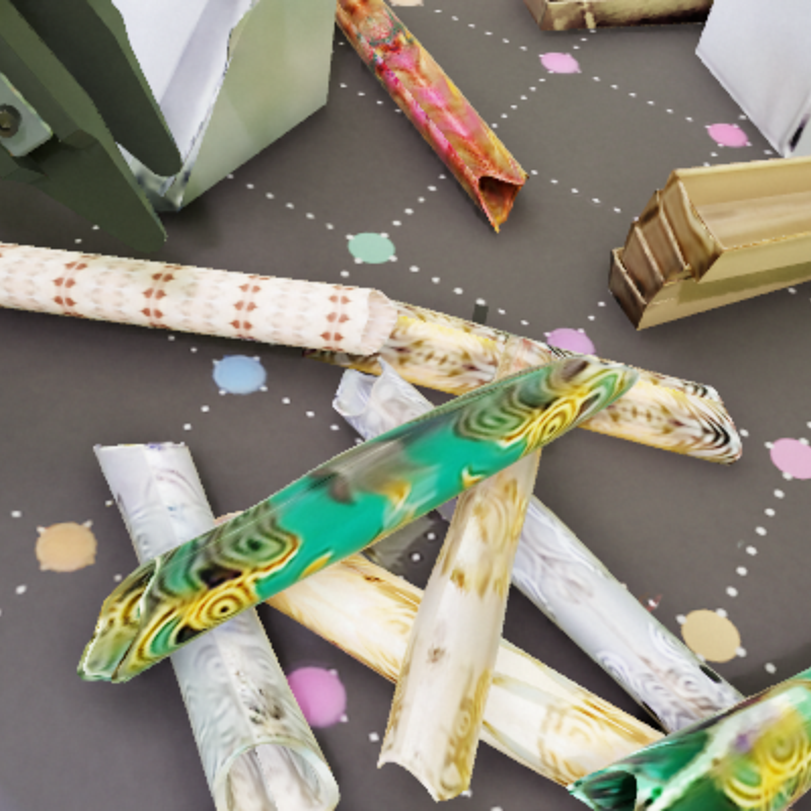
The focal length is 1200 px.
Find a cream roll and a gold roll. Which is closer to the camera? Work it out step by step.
Cream roll: at (246, 299), depth ≈ 30.8 cm
Gold roll: at (475, 609), depth ≈ 23.9 cm
Compare the depths: 23.9 < 30.8
Closer to the camera: gold roll
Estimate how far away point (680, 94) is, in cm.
44.8
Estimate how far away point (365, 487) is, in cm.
24.8
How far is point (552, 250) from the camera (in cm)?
37.6
